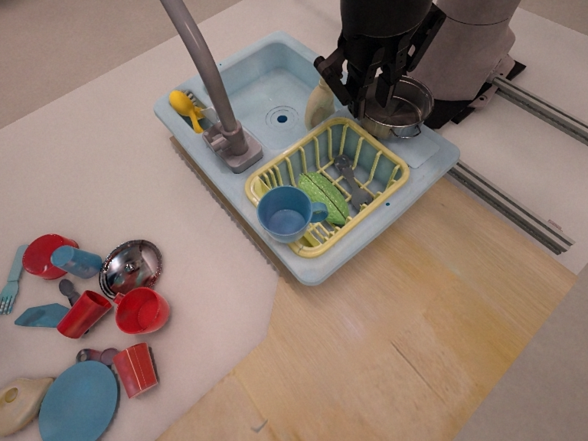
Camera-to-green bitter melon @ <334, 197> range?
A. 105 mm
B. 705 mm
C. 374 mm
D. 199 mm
C
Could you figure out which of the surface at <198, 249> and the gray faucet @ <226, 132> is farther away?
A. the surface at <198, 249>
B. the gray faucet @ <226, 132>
A
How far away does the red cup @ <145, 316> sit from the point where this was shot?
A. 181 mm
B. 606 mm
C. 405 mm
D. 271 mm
C
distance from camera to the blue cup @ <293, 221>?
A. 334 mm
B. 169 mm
A
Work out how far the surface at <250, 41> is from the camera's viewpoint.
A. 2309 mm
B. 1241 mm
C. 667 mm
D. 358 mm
C
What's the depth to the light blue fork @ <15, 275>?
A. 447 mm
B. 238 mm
A
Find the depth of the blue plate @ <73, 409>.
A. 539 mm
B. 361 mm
B
